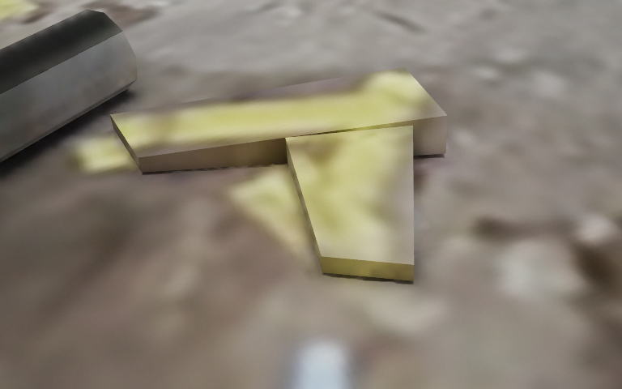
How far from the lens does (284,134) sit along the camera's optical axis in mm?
179

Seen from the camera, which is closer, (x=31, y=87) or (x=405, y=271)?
(x=405, y=271)

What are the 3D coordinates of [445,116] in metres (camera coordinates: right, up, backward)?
(0.035, 0.020, -0.178)

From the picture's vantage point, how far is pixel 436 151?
0.603 ft

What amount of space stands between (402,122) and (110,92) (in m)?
0.09

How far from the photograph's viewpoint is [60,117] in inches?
7.64

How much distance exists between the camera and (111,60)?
0.662ft

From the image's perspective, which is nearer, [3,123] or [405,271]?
[405,271]

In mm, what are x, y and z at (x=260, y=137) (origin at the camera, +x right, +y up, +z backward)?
(-13, 15, -180)

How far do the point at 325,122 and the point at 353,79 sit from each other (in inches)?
0.84

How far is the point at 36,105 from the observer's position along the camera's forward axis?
0.608 feet

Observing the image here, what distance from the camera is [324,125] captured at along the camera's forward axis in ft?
0.59

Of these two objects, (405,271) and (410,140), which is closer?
(405,271)

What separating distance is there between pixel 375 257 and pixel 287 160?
4.6 centimetres

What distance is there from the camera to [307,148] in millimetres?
175

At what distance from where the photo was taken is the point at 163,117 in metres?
0.19

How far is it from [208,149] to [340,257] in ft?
0.17
